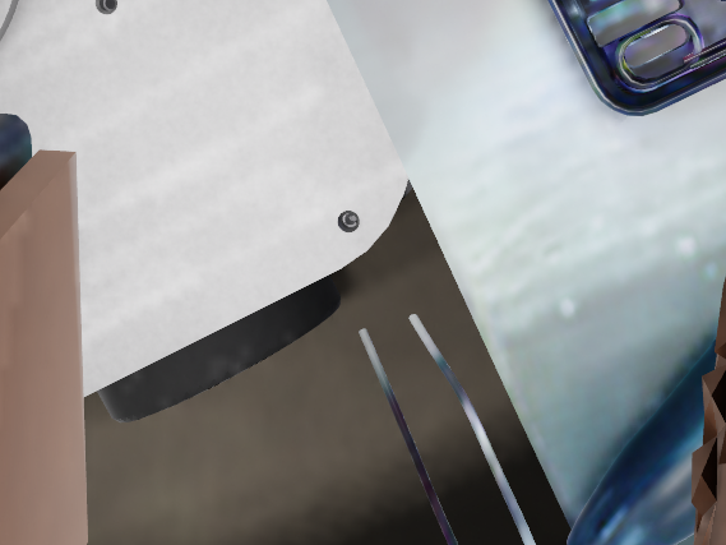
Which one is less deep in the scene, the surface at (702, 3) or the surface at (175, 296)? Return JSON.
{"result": "surface at (702, 3)"}
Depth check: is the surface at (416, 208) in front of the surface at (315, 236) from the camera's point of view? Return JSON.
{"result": false}
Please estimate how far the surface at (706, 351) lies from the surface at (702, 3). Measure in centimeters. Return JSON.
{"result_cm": 11.0}
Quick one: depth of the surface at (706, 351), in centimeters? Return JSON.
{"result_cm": 48.5}
